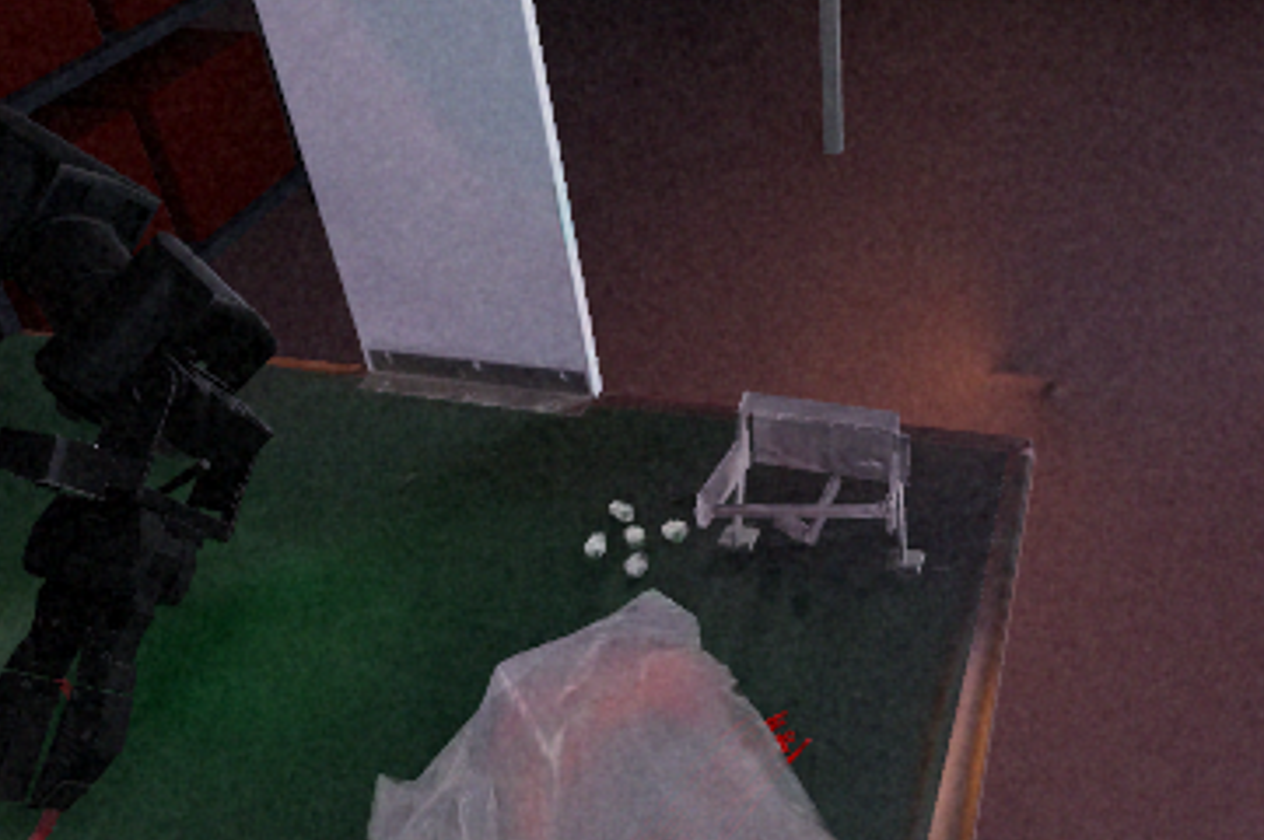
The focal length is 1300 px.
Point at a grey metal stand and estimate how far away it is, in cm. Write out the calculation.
Location: (821, 439)
Edges: (807, 542), (828, 402)
Size in pixels = √((828 − 807)² + (542 − 402)²) = 142 px
True size ≈ 10.1 cm
Distance = focal length × true size / size in pixels = 1300 × 10.1 / 142 = 92.5 cm
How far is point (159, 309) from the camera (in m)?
0.87
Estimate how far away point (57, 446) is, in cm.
72.7
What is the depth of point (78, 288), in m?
0.89
